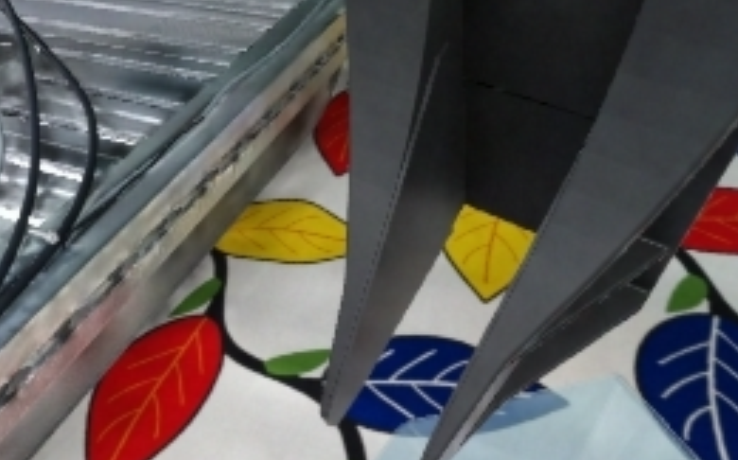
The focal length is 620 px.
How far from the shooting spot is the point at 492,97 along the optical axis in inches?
6.29

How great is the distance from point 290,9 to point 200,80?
12.1cm

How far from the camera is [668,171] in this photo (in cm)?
11.6

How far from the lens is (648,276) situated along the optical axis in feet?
0.559

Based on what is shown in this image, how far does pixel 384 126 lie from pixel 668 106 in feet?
0.172

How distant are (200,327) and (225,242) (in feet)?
0.258

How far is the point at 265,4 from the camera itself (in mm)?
515

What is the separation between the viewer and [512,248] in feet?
1.320

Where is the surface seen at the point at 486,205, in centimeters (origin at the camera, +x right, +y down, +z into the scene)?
(3.2, -0.4, 19.6)

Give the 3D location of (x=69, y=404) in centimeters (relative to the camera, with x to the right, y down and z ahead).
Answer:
(-15.7, 9.0, 29.1)

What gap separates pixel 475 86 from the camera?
16.0 cm

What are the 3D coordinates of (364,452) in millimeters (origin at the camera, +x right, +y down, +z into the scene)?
(-5, 106, 279)

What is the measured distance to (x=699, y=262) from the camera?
1.305ft

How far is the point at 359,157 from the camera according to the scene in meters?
0.145

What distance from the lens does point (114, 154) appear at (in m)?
0.341
